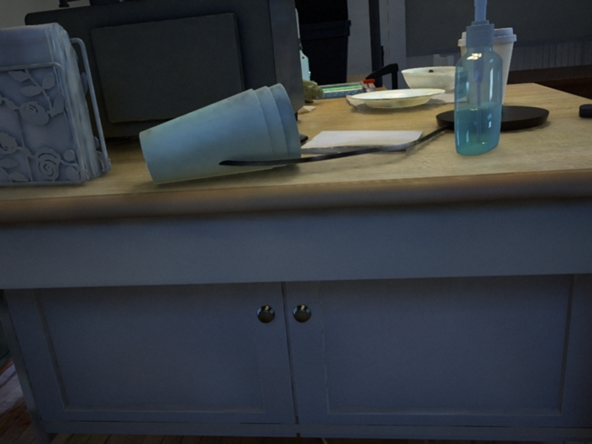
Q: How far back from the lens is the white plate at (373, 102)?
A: 37.3 inches
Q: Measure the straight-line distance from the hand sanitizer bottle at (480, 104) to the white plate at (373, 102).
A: 16.9 inches
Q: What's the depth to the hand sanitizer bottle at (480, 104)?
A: 21.0 inches
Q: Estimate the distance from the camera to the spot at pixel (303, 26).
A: 78.5 inches
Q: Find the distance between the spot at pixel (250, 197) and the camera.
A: 19.9 inches
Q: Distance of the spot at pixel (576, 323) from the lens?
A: 30.1 inches
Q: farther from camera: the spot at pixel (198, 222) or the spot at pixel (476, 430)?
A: the spot at pixel (476, 430)
